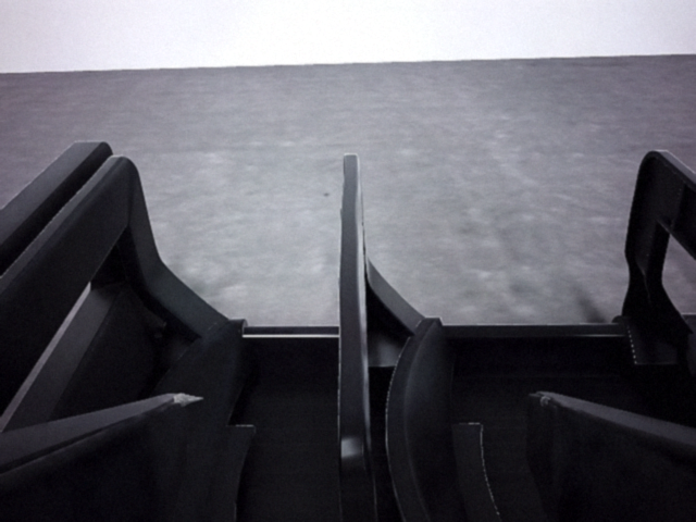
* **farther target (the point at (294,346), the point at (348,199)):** point at (294,346)
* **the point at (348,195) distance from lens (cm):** 14
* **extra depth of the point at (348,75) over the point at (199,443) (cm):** 38
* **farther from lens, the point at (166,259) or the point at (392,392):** point at (166,259)
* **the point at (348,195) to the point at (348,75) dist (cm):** 42
